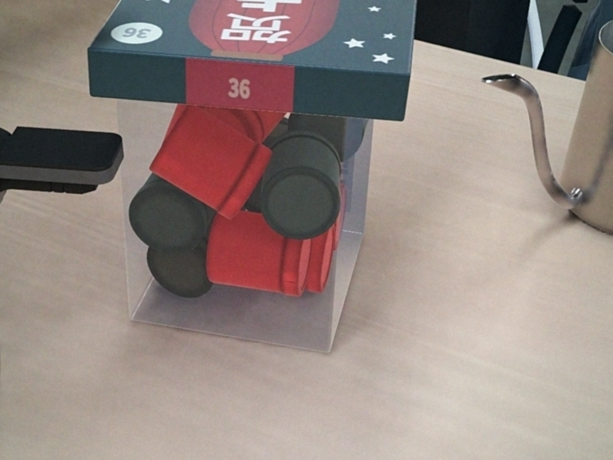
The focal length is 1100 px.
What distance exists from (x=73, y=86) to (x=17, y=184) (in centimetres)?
23.4

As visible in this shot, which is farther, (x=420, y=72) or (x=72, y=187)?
(x=420, y=72)

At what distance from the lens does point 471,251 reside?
0.481 meters

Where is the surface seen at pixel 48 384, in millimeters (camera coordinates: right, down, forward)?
(-94, 56, 402)

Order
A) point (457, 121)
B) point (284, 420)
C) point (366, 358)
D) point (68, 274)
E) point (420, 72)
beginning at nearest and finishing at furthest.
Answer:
point (284, 420), point (366, 358), point (68, 274), point (457, 121), point (420, 72)

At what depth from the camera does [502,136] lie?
0.564 metres

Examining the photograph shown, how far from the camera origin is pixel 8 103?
1.873ft

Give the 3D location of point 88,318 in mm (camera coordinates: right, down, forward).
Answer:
(-85, 35, 433)

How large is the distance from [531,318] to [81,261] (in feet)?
0.614

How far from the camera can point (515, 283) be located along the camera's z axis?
0.463m

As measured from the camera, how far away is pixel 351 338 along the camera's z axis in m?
0.429

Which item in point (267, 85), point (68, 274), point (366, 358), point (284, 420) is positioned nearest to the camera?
point (267, 85)

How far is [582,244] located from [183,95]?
0.226 m

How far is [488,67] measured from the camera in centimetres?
62.9

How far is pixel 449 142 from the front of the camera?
0.557 m

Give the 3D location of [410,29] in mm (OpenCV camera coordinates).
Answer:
(33, -63, 348)

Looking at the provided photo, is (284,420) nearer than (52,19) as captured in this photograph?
Yes

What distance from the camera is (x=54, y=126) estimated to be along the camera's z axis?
21.80 inches

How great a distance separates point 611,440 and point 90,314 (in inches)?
7.97

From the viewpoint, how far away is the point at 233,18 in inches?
13.86

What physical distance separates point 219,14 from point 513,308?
178 mm

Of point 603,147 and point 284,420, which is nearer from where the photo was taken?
point 284,420

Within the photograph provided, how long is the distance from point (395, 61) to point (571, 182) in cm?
20.1
